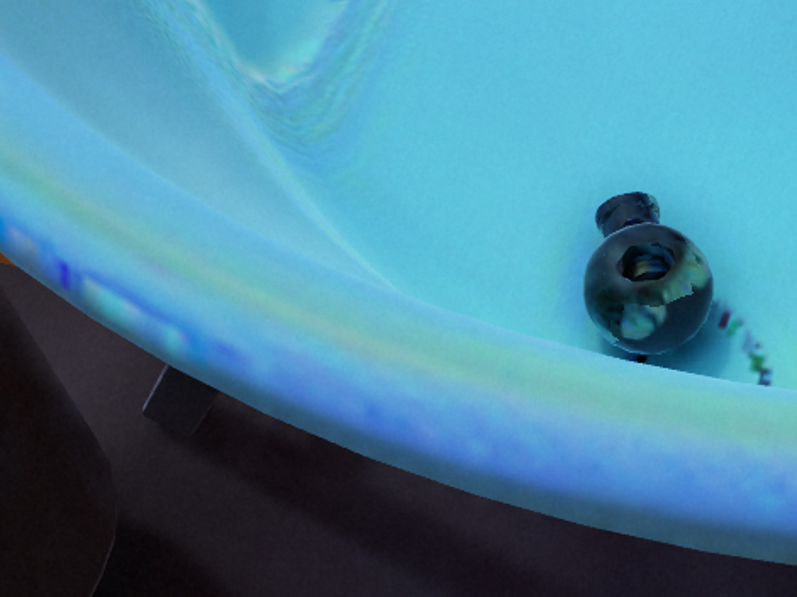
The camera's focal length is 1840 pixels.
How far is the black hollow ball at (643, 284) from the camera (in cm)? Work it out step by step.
Physical size ≈ 1.8 cm
Opposite edges: (603, 239), (691, 337)
Size in the image = √((691 - 603)² + (337 - 239)²) = 132 px
Depth = focal length × physical size / size in the image = 1840 × 1.8 / 132 = 25.1 cm
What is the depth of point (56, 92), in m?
0.19
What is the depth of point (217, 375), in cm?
16.1
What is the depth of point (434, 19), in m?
0.30
